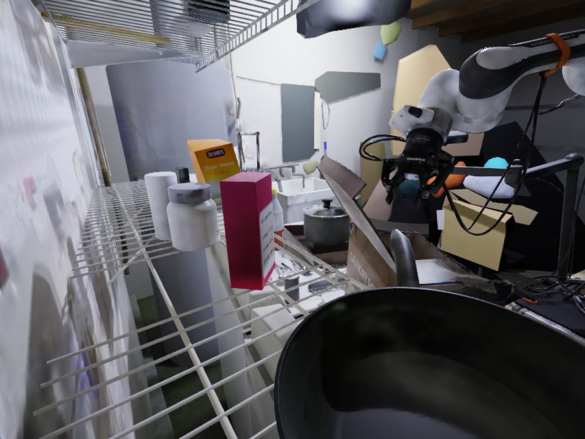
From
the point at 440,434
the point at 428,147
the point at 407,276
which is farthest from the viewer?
the point at 428,147

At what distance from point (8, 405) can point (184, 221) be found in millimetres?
285

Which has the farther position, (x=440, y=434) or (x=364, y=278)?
(x=364, y=278)

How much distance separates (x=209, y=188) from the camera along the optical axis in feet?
1.53

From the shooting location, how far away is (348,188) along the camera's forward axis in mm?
362

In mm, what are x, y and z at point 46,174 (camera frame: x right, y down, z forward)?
(-320, -59, 391)

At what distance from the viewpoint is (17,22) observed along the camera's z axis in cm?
41.3

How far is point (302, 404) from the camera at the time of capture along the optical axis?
0.17 meters

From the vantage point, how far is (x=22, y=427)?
7.53 inches

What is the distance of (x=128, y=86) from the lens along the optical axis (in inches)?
52.17

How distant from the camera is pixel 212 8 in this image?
534mm

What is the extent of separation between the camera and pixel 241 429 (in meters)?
1.08

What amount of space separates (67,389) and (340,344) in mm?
276

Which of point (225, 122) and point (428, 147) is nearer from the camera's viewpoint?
point (428, 147)

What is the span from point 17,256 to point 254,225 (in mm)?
197

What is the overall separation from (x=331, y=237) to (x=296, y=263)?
16.2cm

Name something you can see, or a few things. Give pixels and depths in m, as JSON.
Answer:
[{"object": "grey cooking pot", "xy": [340, 229], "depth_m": 1.073}, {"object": "white tub", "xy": [186, 232], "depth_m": 0.450}, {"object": "dark pink box", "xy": [242, 241], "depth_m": 0.330}]

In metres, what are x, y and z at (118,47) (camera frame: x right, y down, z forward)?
(-0.478, -0.475, 0.817)
